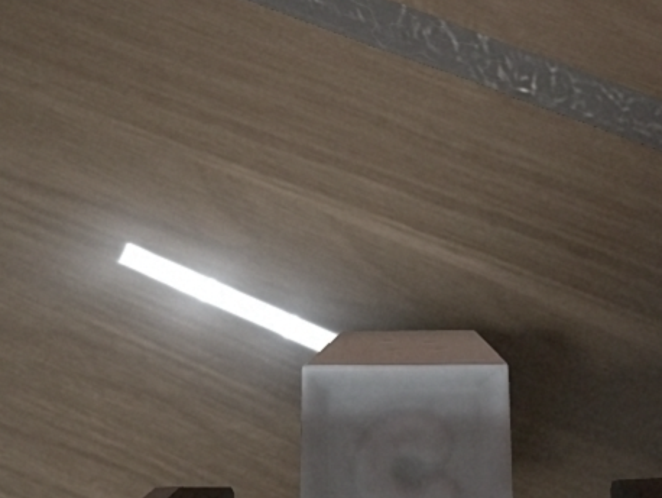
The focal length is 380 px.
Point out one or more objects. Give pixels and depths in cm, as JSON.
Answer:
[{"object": "small white box", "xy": [373, 453], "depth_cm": 9.1}]

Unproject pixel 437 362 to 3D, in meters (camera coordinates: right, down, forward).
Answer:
(0.029, 0.028, 0.090)

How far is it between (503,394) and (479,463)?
18 millimetres

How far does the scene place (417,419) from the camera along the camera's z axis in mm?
90

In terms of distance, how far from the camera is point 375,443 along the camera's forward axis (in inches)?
3.60

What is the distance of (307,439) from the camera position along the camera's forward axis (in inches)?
3.76

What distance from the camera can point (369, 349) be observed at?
0.111m

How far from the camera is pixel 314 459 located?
9.5 centimetres

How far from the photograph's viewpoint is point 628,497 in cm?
6.1

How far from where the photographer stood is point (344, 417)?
0.314 feet

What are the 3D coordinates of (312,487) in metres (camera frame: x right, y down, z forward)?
(0.000, 0.057, 0.095)

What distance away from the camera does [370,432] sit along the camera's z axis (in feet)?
0.304
